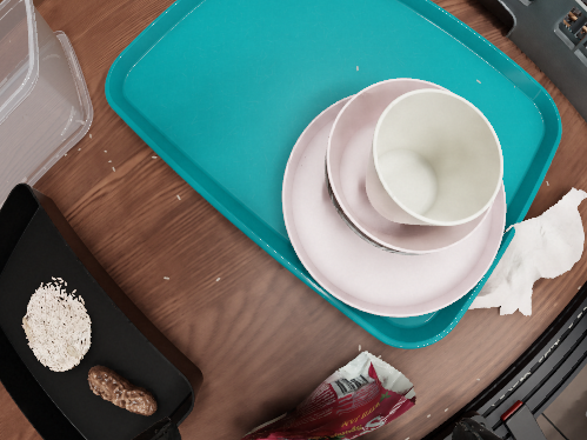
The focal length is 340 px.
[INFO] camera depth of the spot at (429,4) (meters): 0.283
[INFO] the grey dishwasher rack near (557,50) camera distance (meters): 0.245
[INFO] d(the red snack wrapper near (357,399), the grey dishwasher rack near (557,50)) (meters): 0.393
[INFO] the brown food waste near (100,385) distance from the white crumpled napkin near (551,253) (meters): 0.422
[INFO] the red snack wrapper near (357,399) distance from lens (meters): 0.237
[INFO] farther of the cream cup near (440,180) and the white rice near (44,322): white rice
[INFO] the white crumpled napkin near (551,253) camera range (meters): 0.234
